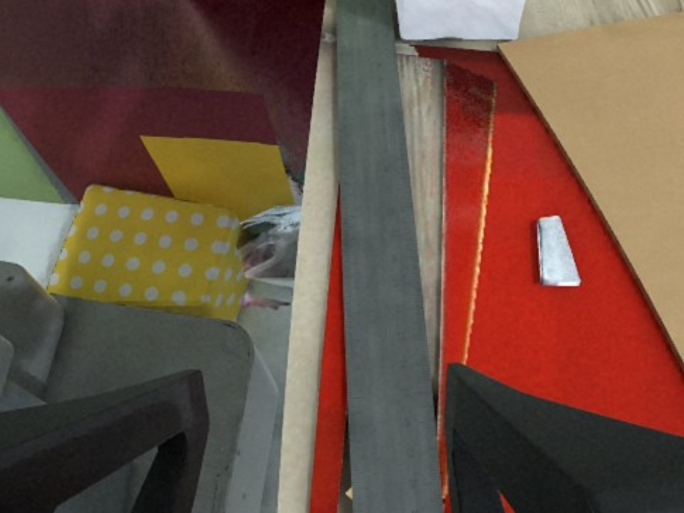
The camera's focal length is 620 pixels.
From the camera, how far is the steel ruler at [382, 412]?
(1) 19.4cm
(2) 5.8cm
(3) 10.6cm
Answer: (1)
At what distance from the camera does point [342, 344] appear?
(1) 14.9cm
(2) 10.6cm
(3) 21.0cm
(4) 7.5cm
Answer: (3)
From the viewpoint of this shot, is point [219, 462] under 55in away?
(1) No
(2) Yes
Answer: (2)
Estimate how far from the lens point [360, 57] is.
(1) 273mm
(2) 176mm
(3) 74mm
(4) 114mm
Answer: (1)
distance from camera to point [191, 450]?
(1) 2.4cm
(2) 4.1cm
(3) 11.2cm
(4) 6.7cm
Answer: (3)
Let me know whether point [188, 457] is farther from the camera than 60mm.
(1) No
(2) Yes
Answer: (2)
